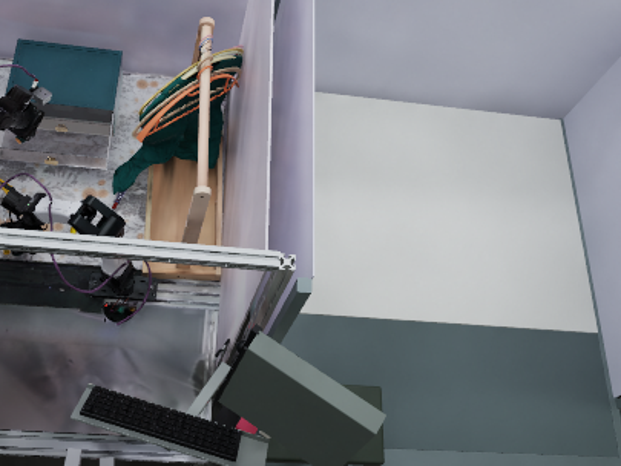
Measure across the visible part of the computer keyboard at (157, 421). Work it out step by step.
Actual span ≈ 36.6 cm
Opposite edges: (87, 400), (238, 446)
Span in the image = √((238 − 87)² + (446 − 400)²) = 158 px
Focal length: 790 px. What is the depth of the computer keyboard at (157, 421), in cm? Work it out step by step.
Distance from the camera = focal length × actual span ÷ span in the image = 790 × 36.6 ÷ 158 = 183.0 cm
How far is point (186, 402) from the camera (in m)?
2.26
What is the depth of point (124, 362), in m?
2.28
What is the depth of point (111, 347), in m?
2.29
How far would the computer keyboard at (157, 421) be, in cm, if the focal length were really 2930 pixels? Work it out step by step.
Distance from the camera = focal length × actual span ÷ span in the image = 2930 × 36.6 ÷ 158 = 678.7 cm
